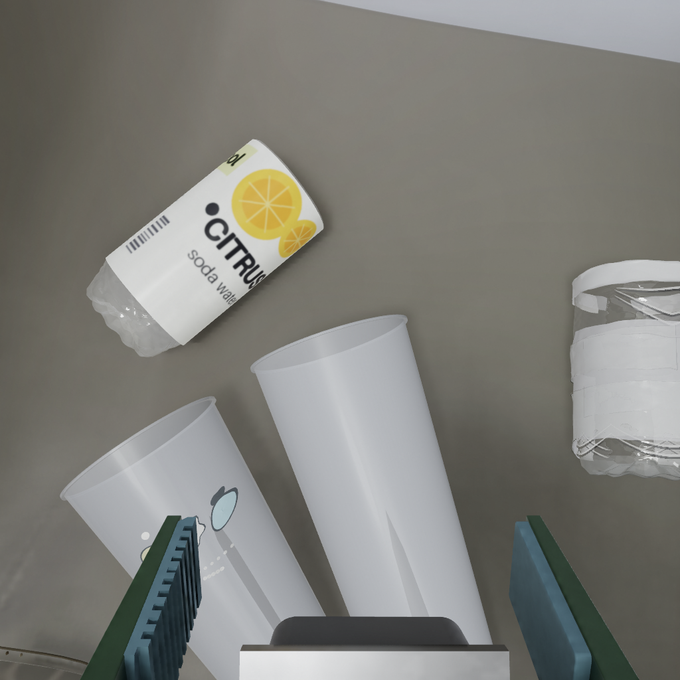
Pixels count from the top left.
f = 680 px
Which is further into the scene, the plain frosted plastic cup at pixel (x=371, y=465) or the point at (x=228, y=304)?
The point at (x=228, y=304) is the more distant one.
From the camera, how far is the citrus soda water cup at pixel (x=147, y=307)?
Around 33cm.
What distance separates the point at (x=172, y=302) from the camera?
Somewhere near 33cm.
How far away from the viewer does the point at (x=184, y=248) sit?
I'd estimate 33cm.
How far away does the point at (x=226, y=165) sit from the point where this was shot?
Depth: 35cm.
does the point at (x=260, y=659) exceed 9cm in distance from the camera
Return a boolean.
false
